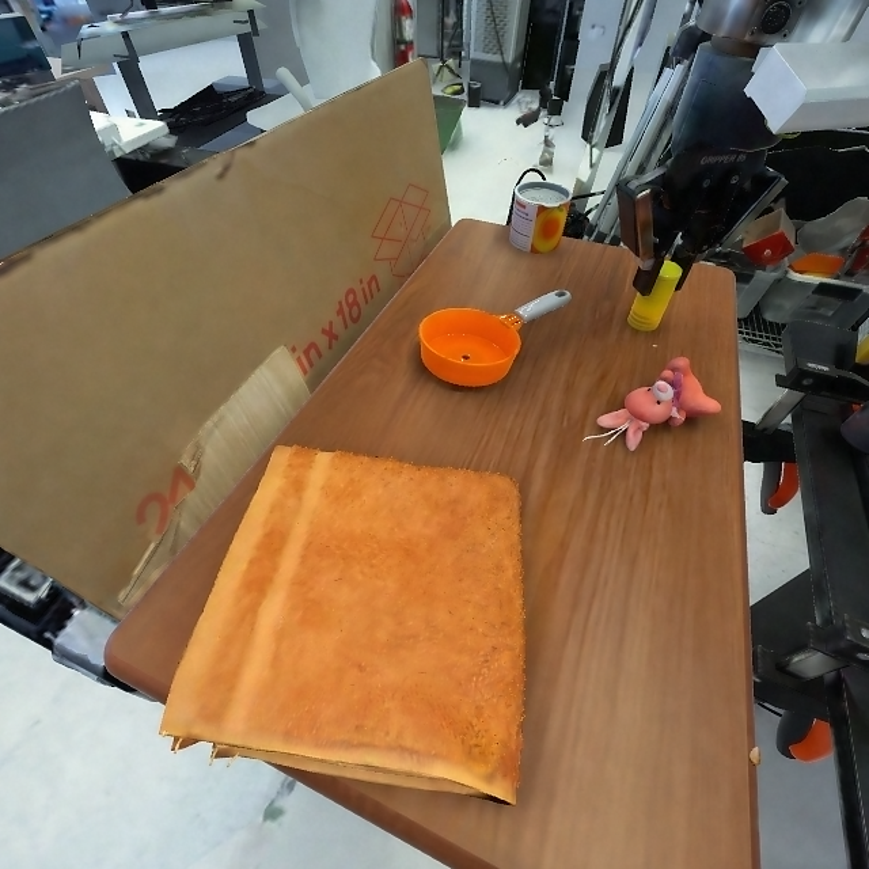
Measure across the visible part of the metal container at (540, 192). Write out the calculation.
Physical size ≈ 6.7 cm
Opposite edges: (514, 187), (571, 199)
Size in the image = √((571 − 514)² + (199 − 187)²) = 58 px
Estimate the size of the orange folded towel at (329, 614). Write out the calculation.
Physical size ≈ 16.6 cm
Opposite edges: (209, 598), (524, 641)
Size in the image = √((524 − 209)² + (641 − 598)²) = 318 px
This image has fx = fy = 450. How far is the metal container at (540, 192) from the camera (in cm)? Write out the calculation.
Distance = focal length × physical size ÷ size in the image = 450 × 6.7 ÷ 58 = 52.0 cm
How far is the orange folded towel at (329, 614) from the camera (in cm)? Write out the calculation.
Distance = focal length × physical size ÷ size in the image = 450 × 16.6 ÷ 318 = 23.5 cm
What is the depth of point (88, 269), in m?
0.24
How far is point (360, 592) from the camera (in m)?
0.25
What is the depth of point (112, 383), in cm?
26.2
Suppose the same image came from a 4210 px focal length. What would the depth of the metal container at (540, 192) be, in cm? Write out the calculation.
Distance = focal length × physical size ÷ size in the image = 4210 × 6.7 ÷ 58 = 486.3 cm
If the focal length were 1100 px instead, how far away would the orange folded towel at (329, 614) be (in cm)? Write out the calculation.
Distance = focal length × physical size ÷ size in the image = 1100 × 16.6 ÷ 318 = 57.4 cm
